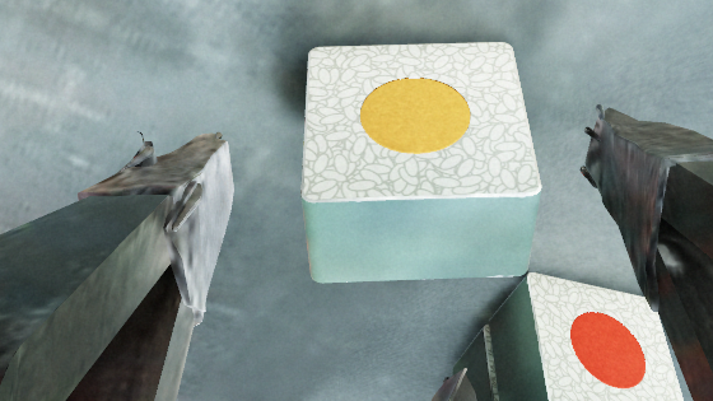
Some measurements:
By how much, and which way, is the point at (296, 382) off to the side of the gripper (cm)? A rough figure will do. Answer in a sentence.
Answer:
The left/right gap between the gripper fingers and the point at (296, 382) measures 3 cm to the left.
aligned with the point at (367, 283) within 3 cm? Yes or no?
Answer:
no
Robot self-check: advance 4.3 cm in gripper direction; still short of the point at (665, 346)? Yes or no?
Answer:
no
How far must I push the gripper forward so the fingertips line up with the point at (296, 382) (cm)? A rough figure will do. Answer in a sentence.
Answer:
Moving straight along its axis, the tool tip reaches the level of the point at (296, 382) after 4 cm.
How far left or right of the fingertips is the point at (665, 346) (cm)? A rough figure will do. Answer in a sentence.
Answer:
The side offset from the fingertips to the point at (665, 346) works out to 6 cm to the right.
